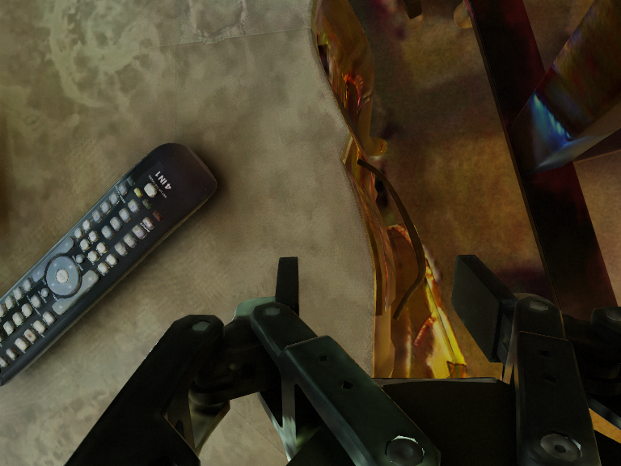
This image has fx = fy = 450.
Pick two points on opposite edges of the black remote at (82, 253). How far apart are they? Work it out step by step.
Actual size ≈ 4.9 cm
Edge pixels: (64, 234), (113, 287)
Size in pixels = √((113 - 64)² + (287 - 234)²) = 72 px
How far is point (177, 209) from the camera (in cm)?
27.5
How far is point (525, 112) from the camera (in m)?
0.562
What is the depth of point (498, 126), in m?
0.793
